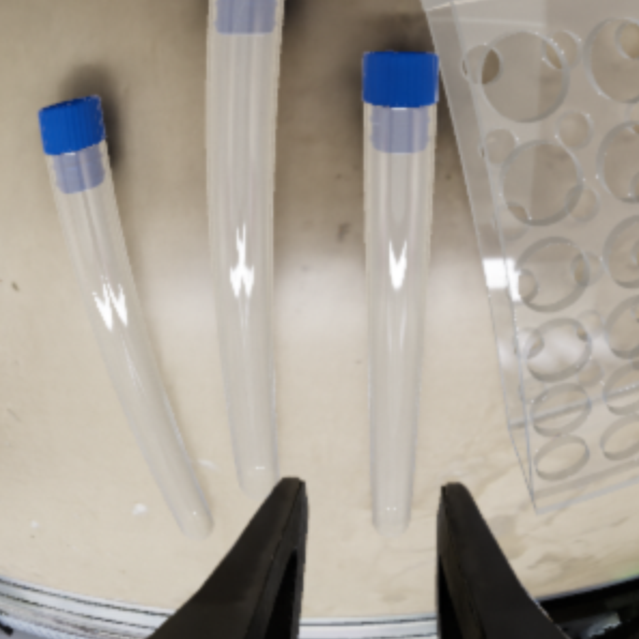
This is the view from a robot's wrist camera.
Q: The spot at pixel (x=276, y=510) is how far from the clear test tube rack at (x=579, y=433)?
A: 0.075 m
Q: The spot at pixel (x=119, y=513) is how far from the spot at pixel (x=315, y=270)?
A: 0.149 m
Q: The spot at pixel (x=67, y=330) is how far from the spot at pixel (x=448, y=186)?
A: 0.119 m
Q: The spot at pixel (x=265, y=571) is how far from the spot at pixel (x=5, y=470)?
A: 0.183 m
Q: For this image, determine the depth of the clear test tube rack at (x=579, y=433).
A: 0.106 m
